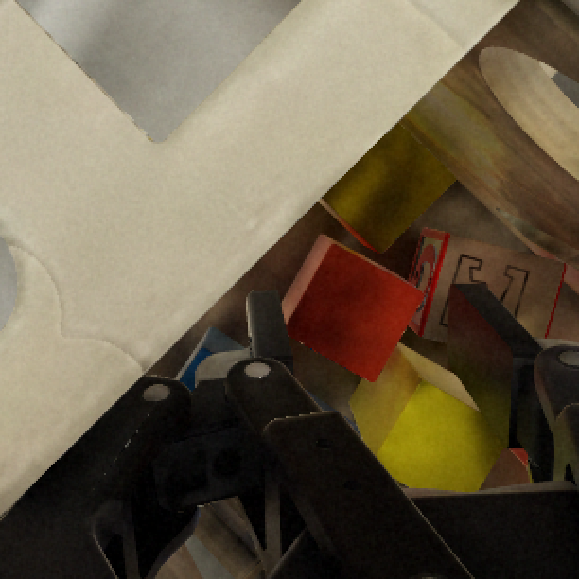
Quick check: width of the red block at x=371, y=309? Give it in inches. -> about 1.0 in
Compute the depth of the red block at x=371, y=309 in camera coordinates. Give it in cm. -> about 16.7 cm
